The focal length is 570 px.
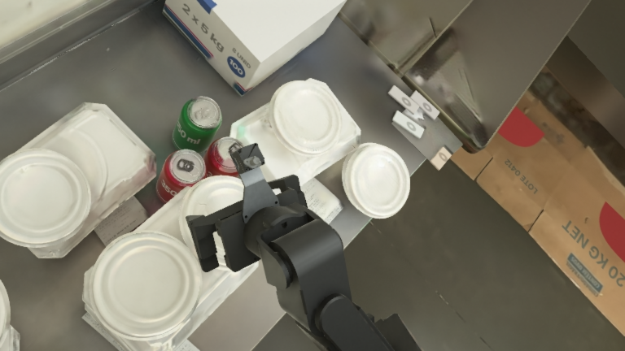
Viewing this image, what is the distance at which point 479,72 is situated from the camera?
136.0 cm

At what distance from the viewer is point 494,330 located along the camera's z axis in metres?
2.066

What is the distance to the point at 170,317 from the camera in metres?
0.713

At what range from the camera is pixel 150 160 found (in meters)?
0.904

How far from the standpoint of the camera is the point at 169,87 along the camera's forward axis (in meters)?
1.020

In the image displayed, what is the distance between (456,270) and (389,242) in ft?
0.950

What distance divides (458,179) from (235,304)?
4.874ft

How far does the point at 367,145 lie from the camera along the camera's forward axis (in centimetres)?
102.8

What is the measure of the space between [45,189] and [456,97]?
0.898 m

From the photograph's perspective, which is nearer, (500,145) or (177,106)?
(177,106)

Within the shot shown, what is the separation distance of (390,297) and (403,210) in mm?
329

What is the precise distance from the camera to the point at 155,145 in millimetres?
976

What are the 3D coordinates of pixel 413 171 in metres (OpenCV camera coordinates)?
(0.206, -0.009, 1.158)

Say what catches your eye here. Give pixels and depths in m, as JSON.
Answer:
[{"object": "green can", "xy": [204, 110], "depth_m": 0.898}]

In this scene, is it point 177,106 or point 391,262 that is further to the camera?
point 391,262

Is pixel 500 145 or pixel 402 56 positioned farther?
pixel 500 145

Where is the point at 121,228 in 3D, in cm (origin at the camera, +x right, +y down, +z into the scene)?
(-30.6, 8.6, 90.7)

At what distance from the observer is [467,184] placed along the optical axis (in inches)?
88.21
